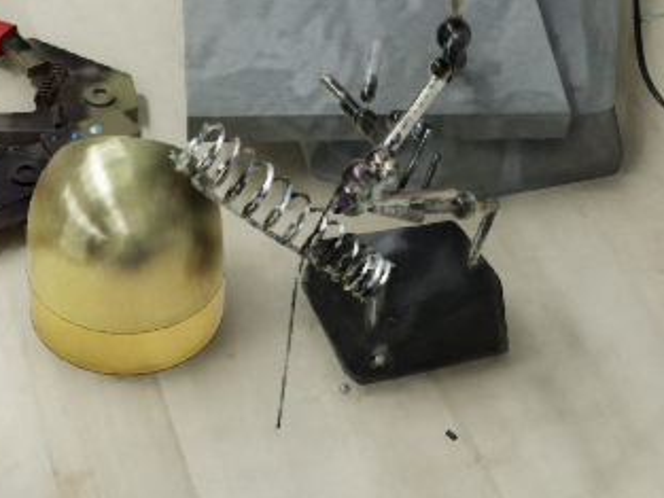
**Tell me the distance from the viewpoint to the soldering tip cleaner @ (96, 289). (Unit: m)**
0.550 m

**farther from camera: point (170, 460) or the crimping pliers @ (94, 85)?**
The crimping pliers @ (94, 85)

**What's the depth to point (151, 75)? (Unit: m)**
0.696 m

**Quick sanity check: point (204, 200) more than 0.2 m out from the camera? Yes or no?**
Yes

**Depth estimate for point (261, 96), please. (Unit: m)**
0.629 m

